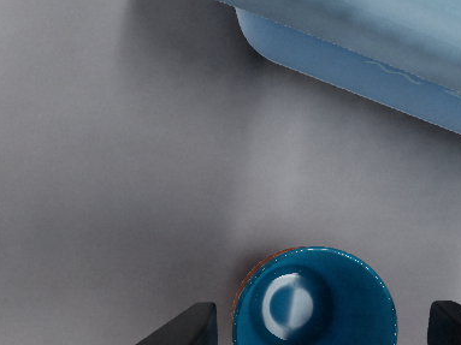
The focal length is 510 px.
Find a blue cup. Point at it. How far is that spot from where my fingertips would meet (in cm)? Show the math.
Where the fingertips would meet: pixel (323, 325), depth ≈ 11.0 cm
Blue cup: pixel (290, 305), depth ≈ 17.5 cm
Ahead = object depth − fingertip depth = 17.5 − 11.0 = 6.5 cm
Right of the fingertips ≈ -0.6 cm
Down from the fingertips ≈ 0.4 cm
Distance = √(ahead² + right² + down²) = √(6.5² + (-0.6)² + 0.4²) = 6.5 cm
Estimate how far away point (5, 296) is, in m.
0.186
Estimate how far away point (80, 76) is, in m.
0.190
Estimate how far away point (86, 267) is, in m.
0.189
